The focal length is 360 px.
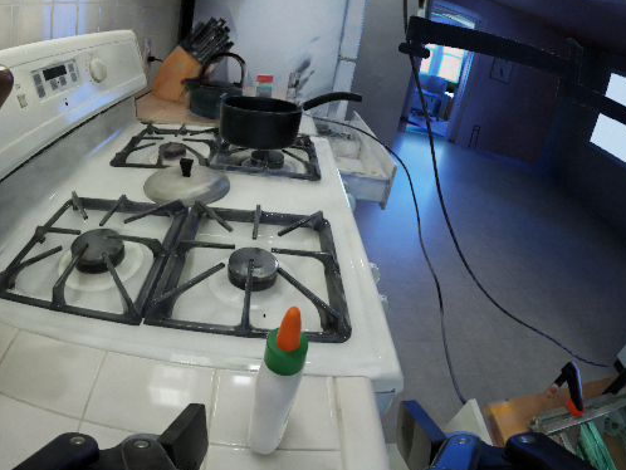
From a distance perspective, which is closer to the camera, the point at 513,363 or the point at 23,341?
the point at 23,341

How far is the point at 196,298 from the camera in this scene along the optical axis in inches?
17.03

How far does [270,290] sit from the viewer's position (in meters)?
0.46

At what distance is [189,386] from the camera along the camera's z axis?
0.29 m

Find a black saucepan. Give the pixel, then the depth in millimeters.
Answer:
(238, 130), 695 millimeters

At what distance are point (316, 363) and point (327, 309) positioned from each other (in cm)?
6.4

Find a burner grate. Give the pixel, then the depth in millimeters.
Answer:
[177,258], 443 millimeters

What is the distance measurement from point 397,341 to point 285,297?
130.8 centimetres

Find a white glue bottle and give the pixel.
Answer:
(265, 415)

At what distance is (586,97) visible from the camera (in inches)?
12.17

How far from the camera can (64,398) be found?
0.779ft

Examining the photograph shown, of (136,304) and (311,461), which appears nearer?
(311,461)

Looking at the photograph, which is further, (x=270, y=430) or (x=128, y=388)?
(x=128, y=388)

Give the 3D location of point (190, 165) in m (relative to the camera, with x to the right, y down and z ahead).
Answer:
(-0.215, -0.122, 0.591)

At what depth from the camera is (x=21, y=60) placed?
35.5cm

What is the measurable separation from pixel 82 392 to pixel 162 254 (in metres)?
0.22

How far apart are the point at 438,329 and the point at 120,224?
1619mm

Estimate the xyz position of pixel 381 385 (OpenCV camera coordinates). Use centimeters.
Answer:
(7.2, 15.6, 34.3)

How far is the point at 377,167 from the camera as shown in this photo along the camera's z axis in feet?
3.85

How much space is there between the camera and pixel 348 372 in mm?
337
